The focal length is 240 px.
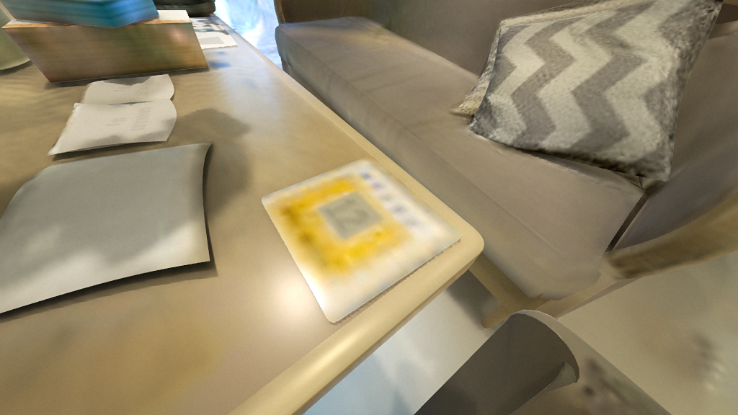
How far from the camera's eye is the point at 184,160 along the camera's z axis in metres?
0.18

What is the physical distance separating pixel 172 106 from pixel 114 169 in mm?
112

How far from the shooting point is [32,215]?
14.8 cm

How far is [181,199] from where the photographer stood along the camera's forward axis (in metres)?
0.16

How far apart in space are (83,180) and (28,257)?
0.06 m

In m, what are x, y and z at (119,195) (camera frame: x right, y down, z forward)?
(-0.167, -0.008, 0.159)

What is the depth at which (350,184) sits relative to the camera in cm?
19.1

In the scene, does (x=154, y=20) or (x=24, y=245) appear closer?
(x=24, y=245)

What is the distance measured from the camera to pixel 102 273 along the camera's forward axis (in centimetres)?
12.4

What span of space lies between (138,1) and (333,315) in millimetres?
414

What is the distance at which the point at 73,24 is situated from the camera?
25.3cm

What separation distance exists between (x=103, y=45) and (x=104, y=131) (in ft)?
0.51

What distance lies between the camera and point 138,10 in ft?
0.90

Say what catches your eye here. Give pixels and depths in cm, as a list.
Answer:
- white folded napkin (138, 217): 14.8 cm

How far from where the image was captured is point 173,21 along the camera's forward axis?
292 millimetres

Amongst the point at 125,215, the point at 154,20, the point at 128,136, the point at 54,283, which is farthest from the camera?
the point at 154,20

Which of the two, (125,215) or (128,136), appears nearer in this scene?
(125,215)

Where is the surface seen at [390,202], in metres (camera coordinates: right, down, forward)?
(0.017, -0.004, 0.181)
